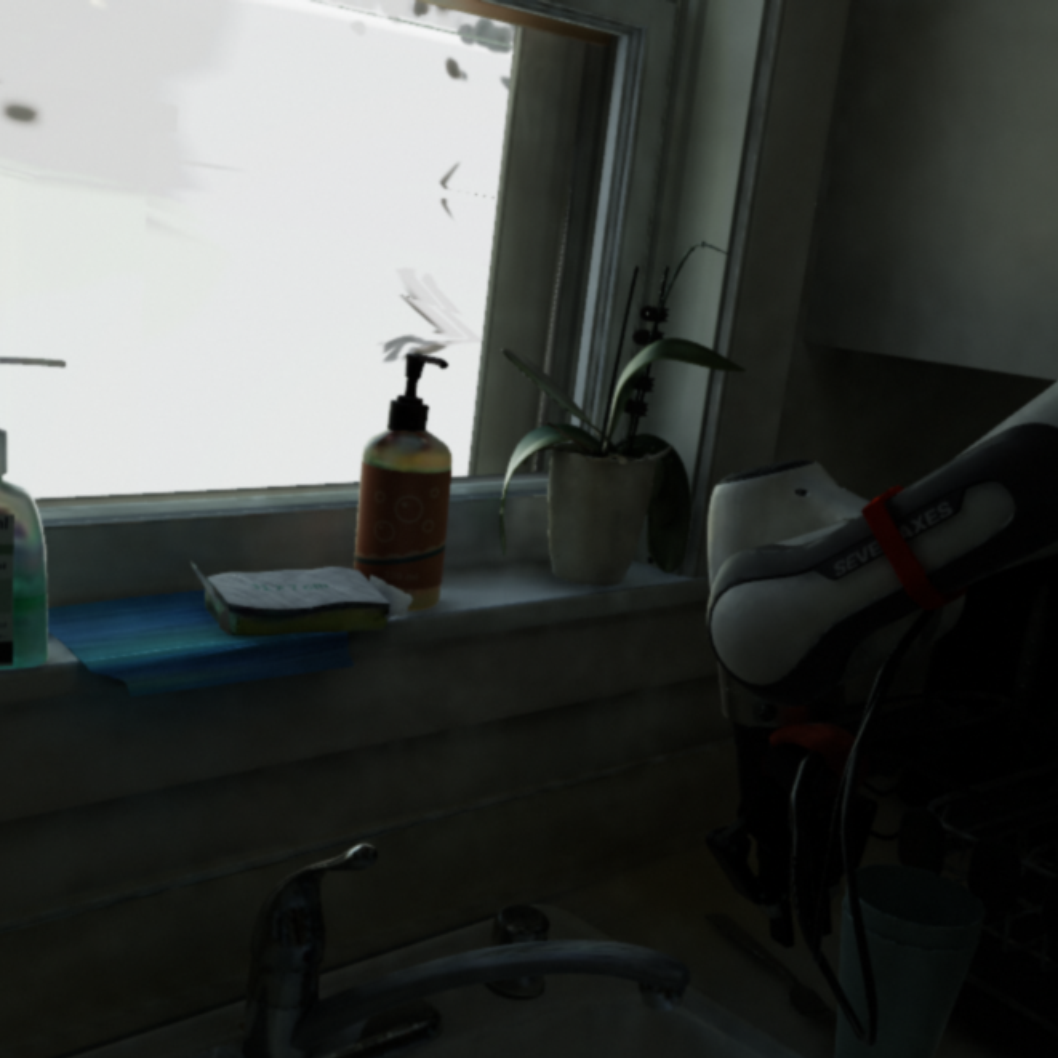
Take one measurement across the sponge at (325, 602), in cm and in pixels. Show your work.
Physical size ≈ 13.6 cm
Edges: (204, 597), (408, 606)
Apparent size = √((408 − 204)² + (606 − 597)²) = 204 px
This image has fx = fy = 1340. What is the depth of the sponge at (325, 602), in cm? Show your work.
Distance = focal length × physical size ÷ apparent size = 1340 × 13.6 ÷ 204 = 89.3 cm
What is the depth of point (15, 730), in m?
0.789
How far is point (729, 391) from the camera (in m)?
1.127
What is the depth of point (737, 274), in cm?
109.5
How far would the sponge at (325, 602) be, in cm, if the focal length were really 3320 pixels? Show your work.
Distance = focal length × physical size ÷ apparent size = 3320 × 13.6 ÷ 204 = 221.3 cm
